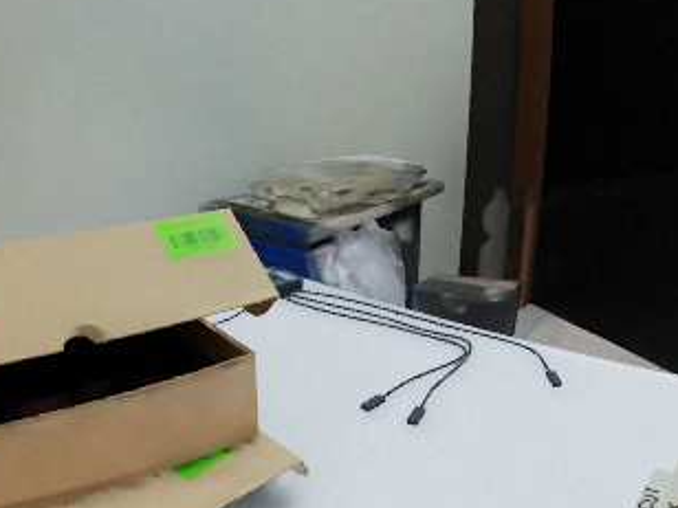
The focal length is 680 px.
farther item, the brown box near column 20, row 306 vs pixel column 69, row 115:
pixel column 69, row 115
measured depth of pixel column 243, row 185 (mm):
1175
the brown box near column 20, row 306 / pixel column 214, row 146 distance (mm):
791
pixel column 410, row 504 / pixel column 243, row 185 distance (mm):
763
